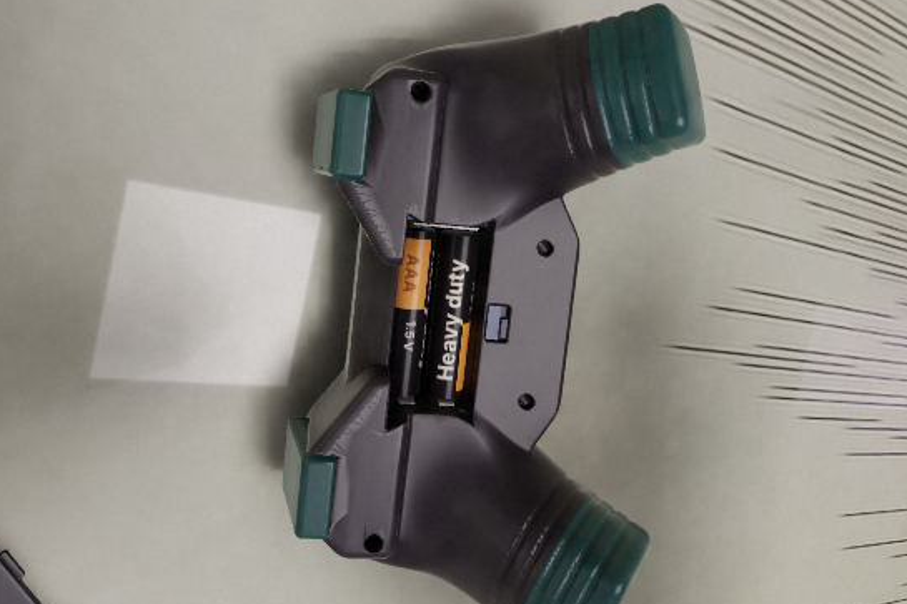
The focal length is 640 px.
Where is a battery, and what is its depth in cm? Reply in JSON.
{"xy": [446, 287], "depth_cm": 16.2}
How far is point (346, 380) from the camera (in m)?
0.17
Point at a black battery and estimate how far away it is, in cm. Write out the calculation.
Location: (411, 305)
Edge pixels: (401, 399), (420, 224)
Span in pixels = sqrt((420 - 401)**2 + (399 - 224)**2) = 176 px
Actual span ~ 4.4 cm
Depth = focal length * actual span / span in pixels = 640 * 4.4 / 176 = 16.0 cm
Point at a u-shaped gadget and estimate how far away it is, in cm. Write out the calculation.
Location: (426, 496)
Edge pixels: (448, 583), (522, 35)
Span in pixels = sqrt((522 - 448)**2 + (583 - 35)**2) = 553 px
Actual span ~ 13.6 cm
Depth = focal length * actual span / span in pixels = 640 * 13.6 / 553 = 15.7 cm
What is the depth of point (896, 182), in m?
0.31
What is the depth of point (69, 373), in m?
0.15
